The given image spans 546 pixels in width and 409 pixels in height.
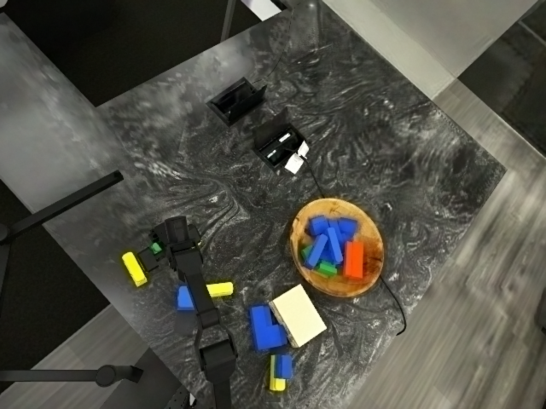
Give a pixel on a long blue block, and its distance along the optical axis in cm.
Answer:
(321, 239), 126.6 cm

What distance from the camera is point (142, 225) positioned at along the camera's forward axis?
1.194 meters

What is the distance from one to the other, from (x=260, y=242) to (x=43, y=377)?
74.0 centimetres

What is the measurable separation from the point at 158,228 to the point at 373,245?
0.750 metres

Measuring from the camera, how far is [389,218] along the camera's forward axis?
1473mm

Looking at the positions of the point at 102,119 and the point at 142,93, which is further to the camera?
the point at 142,93

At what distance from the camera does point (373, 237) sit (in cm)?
133.1

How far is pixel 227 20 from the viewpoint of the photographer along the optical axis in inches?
94.09

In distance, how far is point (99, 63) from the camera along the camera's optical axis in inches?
99.48

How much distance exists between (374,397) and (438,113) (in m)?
1.626

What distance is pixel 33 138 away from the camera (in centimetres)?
120.6

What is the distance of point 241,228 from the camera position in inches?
50.52

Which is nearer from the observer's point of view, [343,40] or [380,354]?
[380,354]

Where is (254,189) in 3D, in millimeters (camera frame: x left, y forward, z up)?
(68, 1358, 55)

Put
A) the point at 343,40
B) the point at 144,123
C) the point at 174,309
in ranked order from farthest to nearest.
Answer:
1. the point at 343,40
2. the point at 144,123
3. the point at 174,309

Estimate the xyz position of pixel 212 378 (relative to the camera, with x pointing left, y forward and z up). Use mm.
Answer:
(130, 795, -377)

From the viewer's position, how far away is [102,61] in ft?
8.332

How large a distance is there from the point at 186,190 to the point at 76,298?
3.660ft

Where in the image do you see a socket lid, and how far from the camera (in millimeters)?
[263, 132], 1420 millimeters

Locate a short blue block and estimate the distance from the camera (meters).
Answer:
(277, 331), 1.149 meters
